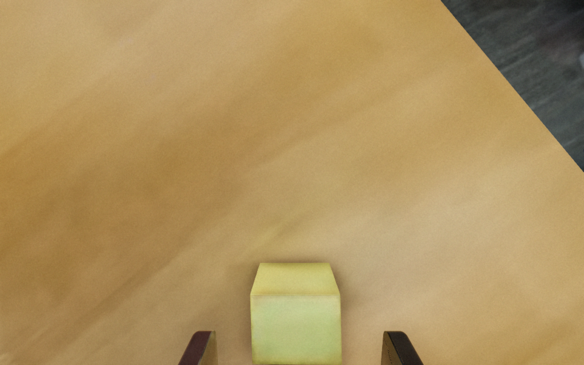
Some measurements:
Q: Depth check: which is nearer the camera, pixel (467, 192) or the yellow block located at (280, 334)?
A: the yellow block located at (280, 334)
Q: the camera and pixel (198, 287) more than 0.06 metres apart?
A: yes
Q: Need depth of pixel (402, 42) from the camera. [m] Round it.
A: approx. 0.13 metres
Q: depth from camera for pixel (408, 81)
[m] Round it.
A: approx. 0.13 metres
